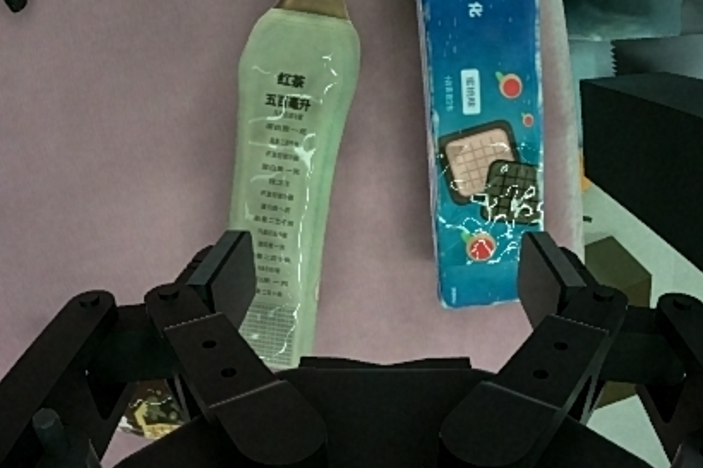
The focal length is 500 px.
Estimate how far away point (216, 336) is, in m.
0.08
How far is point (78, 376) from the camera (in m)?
0.08
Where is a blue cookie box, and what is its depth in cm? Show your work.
Location: (467, 191)
Endpoints: (425, 101), (541, 97)
Size in pixels = sqrt((541 - 425)^2 + (101 - 97)^2) = 116 px
True size: about 5.7 cm
Distance from the camera = focal length * true size / size in pixels = 500 * 5.7 / 116 = 24.6 cm
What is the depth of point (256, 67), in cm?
21.4
